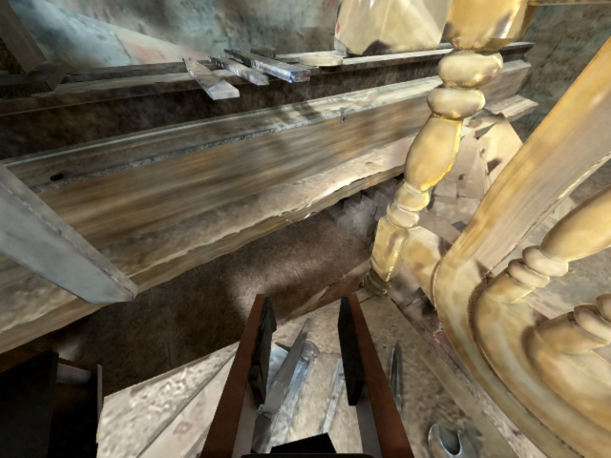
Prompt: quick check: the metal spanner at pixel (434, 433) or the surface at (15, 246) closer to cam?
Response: The surface at (15, 246)

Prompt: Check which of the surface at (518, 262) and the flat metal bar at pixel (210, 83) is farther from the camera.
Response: The flat metal bar at pixel (210, 83)

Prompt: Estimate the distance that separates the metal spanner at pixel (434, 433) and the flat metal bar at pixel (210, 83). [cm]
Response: 46.3cm

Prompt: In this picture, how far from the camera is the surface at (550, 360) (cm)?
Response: 15.5cm

